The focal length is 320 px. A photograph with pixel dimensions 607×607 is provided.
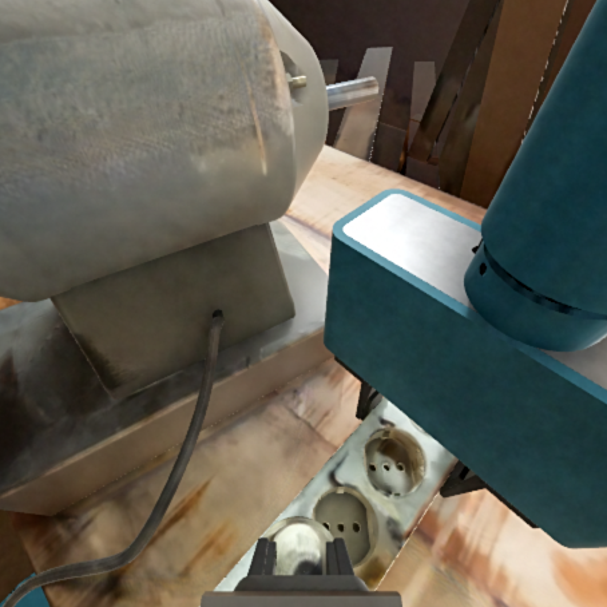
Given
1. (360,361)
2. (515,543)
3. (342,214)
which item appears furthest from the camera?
(342,214)

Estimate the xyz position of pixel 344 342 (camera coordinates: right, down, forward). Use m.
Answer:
(0.022, 0.020, 0.167)

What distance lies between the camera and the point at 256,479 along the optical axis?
0.23 meters

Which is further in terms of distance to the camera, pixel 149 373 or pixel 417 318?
pixel 149 373

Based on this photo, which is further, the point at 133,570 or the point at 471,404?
the point at 133,570

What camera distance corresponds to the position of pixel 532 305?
0.08 m

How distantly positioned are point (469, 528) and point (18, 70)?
12.78 inches

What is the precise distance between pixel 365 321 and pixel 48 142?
13.2 cm

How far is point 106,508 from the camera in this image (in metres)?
0.22

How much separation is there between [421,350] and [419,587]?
0.579 feet

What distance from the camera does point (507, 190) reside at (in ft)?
0.26

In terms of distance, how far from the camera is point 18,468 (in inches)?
7.02

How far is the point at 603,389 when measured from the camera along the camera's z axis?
0.08 meters

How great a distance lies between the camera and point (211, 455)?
0.25m

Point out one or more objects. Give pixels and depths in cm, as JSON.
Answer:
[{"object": "dark grey power cord", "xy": [114, 563], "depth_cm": 16.1}]

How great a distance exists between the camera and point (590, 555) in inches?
8.20

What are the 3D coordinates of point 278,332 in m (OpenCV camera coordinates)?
(-0.018, 0.021, 0.239)

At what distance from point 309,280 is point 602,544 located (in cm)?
21.7
